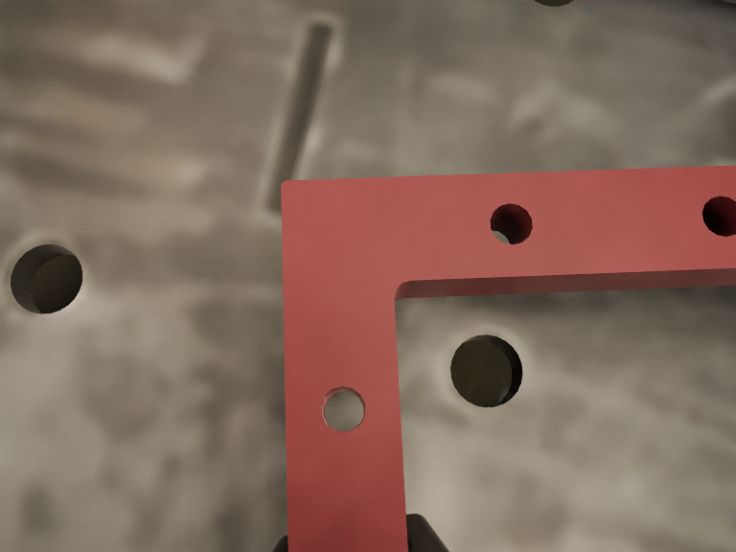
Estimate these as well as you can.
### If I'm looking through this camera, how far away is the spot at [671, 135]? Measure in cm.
about 16.3 cm

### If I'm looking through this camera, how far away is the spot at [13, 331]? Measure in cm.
about 14.9 cm

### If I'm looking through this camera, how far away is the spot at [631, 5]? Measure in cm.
about 17.0 cm

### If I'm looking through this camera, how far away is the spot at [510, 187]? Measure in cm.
about 10.2 cm

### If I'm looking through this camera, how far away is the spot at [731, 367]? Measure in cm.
about 15.2 cm

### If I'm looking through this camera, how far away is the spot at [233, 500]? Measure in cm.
about 14.3 cm

